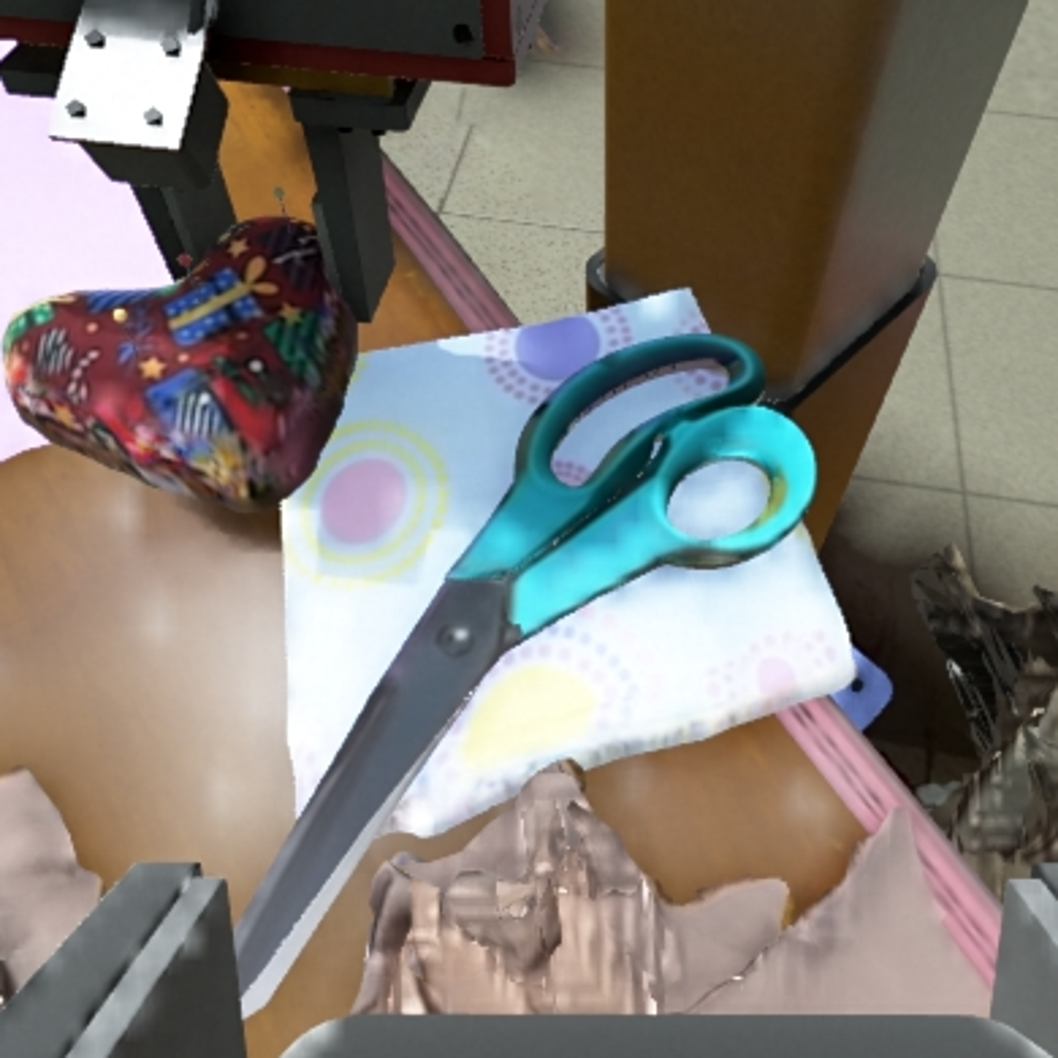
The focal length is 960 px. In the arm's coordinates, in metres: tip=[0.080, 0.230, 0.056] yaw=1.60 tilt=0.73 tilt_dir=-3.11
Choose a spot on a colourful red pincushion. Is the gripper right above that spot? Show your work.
Colourful red pincushion: at (223, 429)
Going straight down, the gripper lands at: (607, 1024)
Gap right in the image ≈ -0.094 m
Gap up in the image ≈ 0.132 m
Image right, in the arm's axes = (cos(yaw), sin(yaw)) = (cos(1.60), sin(1.60)) = (-0.029, 1.000)
Image up, in the arm's axes = (-sin(yaw), cos(yaw)) = (-1.000, -0.029)
Move = gap right * image right + gap up * image up = -0.094 * (-0.029, 1.000) + 0.132 * (-1.000, -0.029) = (-0.129, -0.098) m
Goal = tip + move = (0.080, 0.230) + (-0.129, -0.098) = (-0.049, 0.132) m
Distance to move = sqrt((-0.129)^2 + (-0.098)^2) = 0.162 m
Lined up (within 0.02 m)? 0.162 >= 0.02, so no
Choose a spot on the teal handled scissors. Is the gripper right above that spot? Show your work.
Teal handled scissors: at (565, 549)
Going straight down, the gripper lands at: (607, 1024)
Gap right in the image ≈ -0.011 m
Gap up in the image ≈ 0.116 m
Image right, in the arm's axes = (cos(yaw), sin(yaw)) = (cos(1.60), sin(1.60)) = (-0.029, 1.000)
Image up, in the arm's axes = (-sin(yaw), cos(yaw)) = (-1.000, -0.029)
Move = gap right * image right + gap up * image up = -0.011 * (-0.029, 1.000) + 0.116 * (-1.000, -0.029) = (-0.116, -0.014) m
Goal = tip + move = (0.080, 0.230) + (-0.116, -0.014) = (-0.036, 0.216) m
Distance to move = sqrt((-0.116)^2 + (-0.014)^2) = 0.117 m
Lined up (within 0.02 m)? 0.117 >= 0.02, so no
